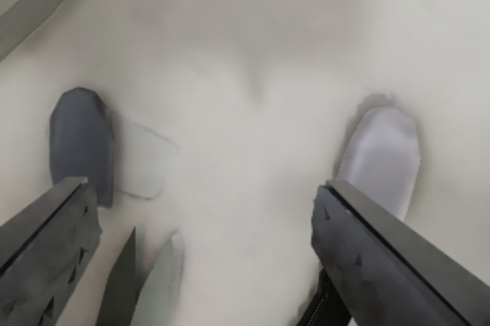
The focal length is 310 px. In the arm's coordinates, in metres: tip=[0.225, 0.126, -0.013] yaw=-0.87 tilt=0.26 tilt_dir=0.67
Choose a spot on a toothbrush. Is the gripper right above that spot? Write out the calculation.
Toothbrush: at (6, 34)
Where the gripper would land: (202, 179)
Offset right in the picture ≈ -0.074 m
Offset up in the picture ≈ 0.055 m
Picture right, in the arm's axes = (cos(yaw), sin(yaw)) = (cos(-0.87), sin(-0.87)) = (0.645, -0.764)
Picture up, in the arm's axes = (-sin(yaw), cos(yaw)) = (0.764, 0.645)
Move = offset right × picture right + offset up × picture up = -0.074 × (0.645, -0.764) + 0.055 × (0.764, 0.645) = (-0.006, 0.092) m
New position = tip + move = (0.225, 0.126) + (-0.006, 0.092) = (0.219, 0.218) m
Length of the move = √((-0.006)² + 0.092²) = 0.092 m
Lined up (within 0.02 m)? 0.092 ≥ 0.02, so no
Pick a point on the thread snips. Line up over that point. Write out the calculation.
Thread snips: at (125, 317)
Where the gripper would land: (202, 179)
Offset right in the picture ≈ -0.031 m
Offset up in the picture ≈ -0.057 m
Picture right, in the arm's axes = (cos(yaw), sin(yaw)) = (cos(-0.87), sin(-0.87)) = (0.645, -0.764)
Picture up, in the arm's axes = (-sin(yaw), cos(yaw)) = (0.764, 0.645)
Move = offset right × picture right + offset up × picture up = -0.031 × (0.645, -0.764) + (-0.057) × (0.764, 0.645) = (-0.064, -0.013) m
New position = tip + move = (0.225, 0.126) + (-0.064, -0.013) = (0.161, 0.113) m
Length of the move = √((-0.064)² + (-0.013)²) = 0.065 m
Lined up already (within 0.02 m)? 0.065 ≥ 0.02, so no
